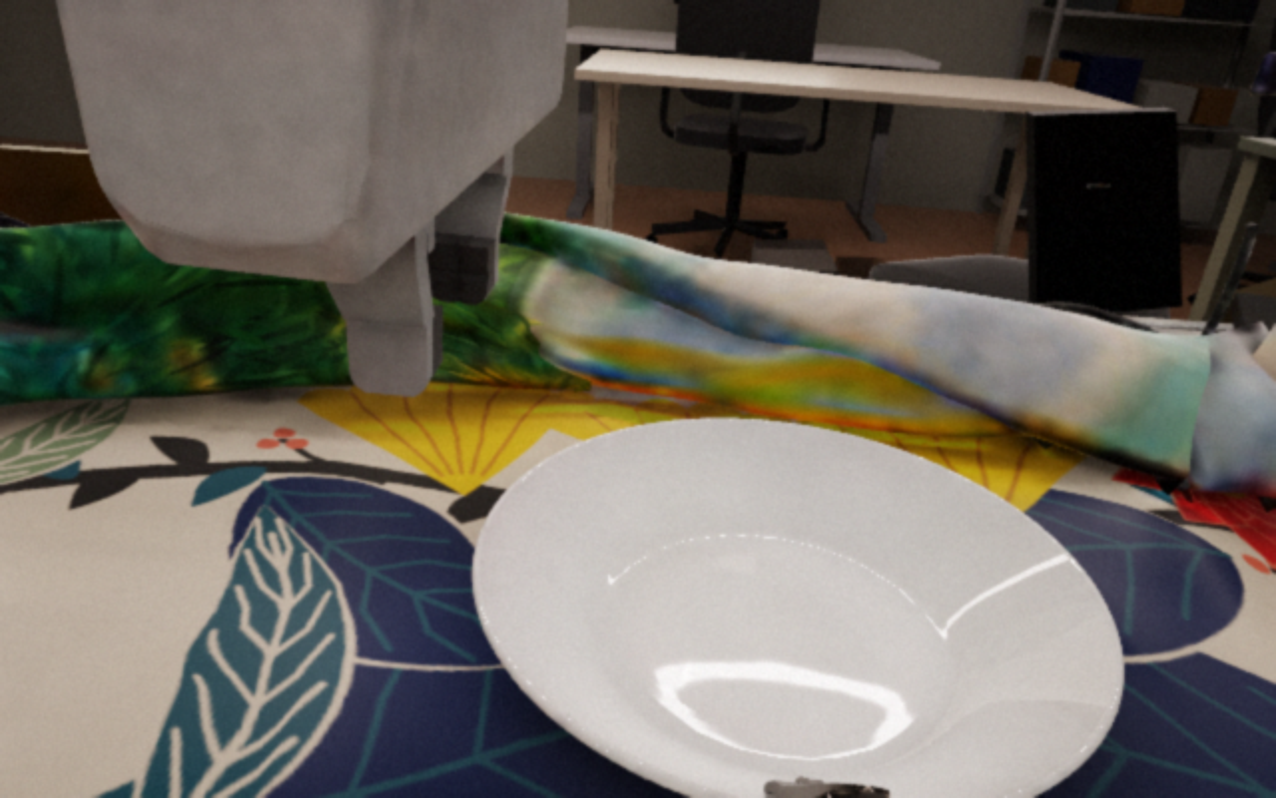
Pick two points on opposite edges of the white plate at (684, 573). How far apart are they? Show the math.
Real size ≈ 19.8 cm
Opposite edges: (477, 608), (1108, 608)
Size in the image = 1108 - 477 = 631 px
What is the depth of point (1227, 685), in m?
0.301
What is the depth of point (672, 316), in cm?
48.5
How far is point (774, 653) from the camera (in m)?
0.292
